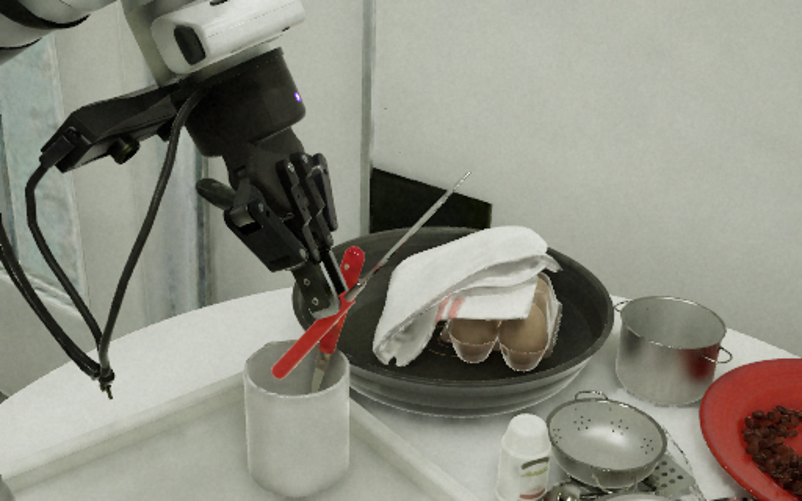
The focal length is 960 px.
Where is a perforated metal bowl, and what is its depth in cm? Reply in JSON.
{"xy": [583, 439], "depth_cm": 81.2}
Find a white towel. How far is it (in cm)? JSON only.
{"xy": [484, 259], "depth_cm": 91.5}
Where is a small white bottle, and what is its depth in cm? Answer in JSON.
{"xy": [530, 465], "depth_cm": 72.6}
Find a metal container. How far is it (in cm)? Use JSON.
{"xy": [679, 337], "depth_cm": 93.5}
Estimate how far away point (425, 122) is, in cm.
129.9
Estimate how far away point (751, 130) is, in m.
1.035
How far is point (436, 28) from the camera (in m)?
1.236
